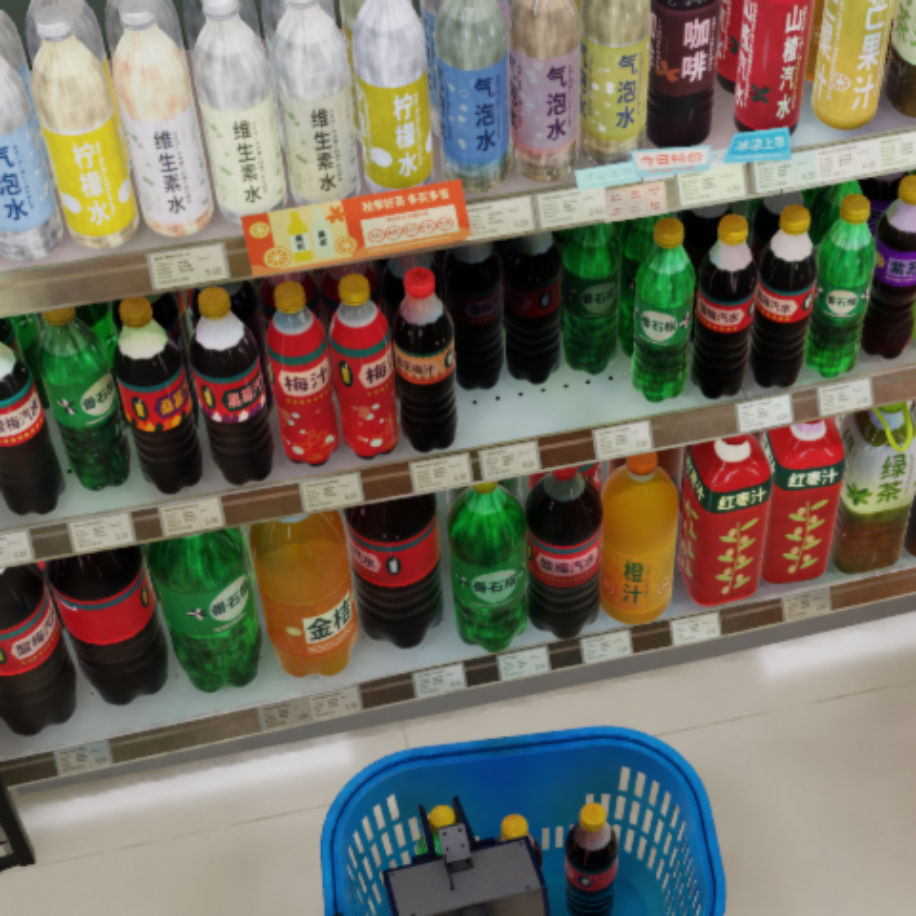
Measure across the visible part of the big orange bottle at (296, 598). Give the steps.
True size ≈ 10.5 cm
Opposite edges: (261, 605), (352, 589)
Apparent size = sqrt((352 - 261)^2 + (605 - 589)^2) = 92 px
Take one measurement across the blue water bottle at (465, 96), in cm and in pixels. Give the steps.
True size ≈ 6.1 cm
Opposite edges: (439, 97), (509, 95)
Apparent size = sqrt((509 - 439)^2 + (97 - 95)^2) = 70 px
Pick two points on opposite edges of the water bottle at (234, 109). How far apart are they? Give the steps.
True size ≈ 6.1 cm
Opposite edges: (202, 115), (274, 103)
Apparent size = sqrt((274 - 202)^2 + (115 - 103)^2) = 73 px
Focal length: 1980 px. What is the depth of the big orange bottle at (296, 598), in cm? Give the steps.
Distance = focal length * true size / apparent size = 1980 * 10.5 / 92 = 226.0 cm
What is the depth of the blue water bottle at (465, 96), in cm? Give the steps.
Distance = focal length * true size / apparent size = 1980 * 6.1 / 70 = 172.5 cm
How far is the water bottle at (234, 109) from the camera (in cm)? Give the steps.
Distance = focal length * true size / apparent size = 1980 * 6.1 / 73 = 165.5 cm
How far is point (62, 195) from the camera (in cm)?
170.0
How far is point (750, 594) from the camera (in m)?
2.437
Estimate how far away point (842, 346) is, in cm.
209.5
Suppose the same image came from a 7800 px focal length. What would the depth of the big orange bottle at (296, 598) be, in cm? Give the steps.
Distance = focal length * true size / apparent size = 7800 * 10.5 / 92 = 890.2 cm
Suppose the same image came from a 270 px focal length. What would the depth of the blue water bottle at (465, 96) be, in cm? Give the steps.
Distance = focal length * true size / apparent size = 270 * 6.1 / 70 = 23.5 cm
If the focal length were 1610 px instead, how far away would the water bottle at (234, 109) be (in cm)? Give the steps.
Distance = focal length * true size / apparent size = 1610 * 6.1 / 73 = 134.5 cm
